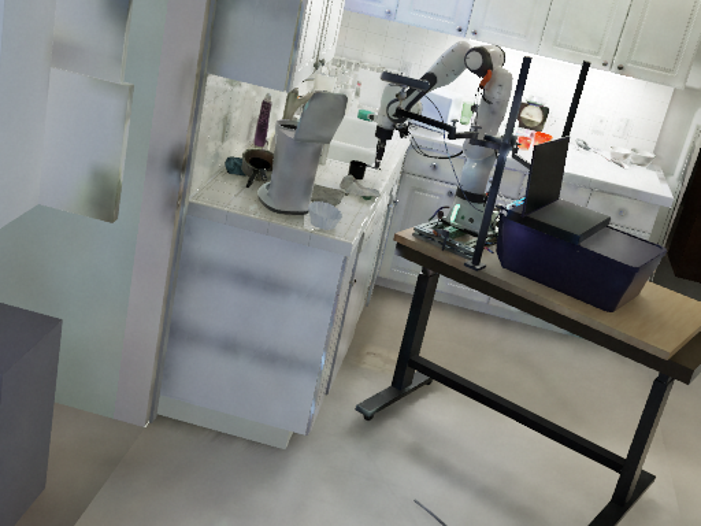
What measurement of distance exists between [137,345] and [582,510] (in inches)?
72.92

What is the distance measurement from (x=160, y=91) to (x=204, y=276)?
2.362ft

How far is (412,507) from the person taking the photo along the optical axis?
3.735 m

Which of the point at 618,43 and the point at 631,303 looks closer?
the point at 631,303

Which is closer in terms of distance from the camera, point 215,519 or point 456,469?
point 215,519

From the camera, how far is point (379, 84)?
5.373 m

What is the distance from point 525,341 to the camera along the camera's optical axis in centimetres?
528.3

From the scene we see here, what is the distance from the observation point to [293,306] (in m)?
3.685

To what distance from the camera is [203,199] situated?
3.648m

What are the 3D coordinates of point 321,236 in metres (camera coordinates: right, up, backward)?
(-0.105, 0.095, -3.550)

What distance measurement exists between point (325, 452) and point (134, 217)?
1200 mm

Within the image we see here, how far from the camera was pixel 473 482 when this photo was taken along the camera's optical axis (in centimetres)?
396.6

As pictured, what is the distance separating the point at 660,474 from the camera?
4.318m

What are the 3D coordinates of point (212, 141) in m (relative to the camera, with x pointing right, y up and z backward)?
(-0.519, 0.457, -3.760)

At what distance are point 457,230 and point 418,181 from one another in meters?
1.280

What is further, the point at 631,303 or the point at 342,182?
the point at 342,182

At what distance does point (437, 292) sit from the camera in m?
5.526

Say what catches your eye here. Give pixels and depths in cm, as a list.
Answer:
- coffee maker (293, 147): 354.6 cm
- plastic tub (609, 254): 358.9 cm
- laptop (559, 214): 375.9 cm
- purple dish soap bottle (264, 110): 429.6 cm
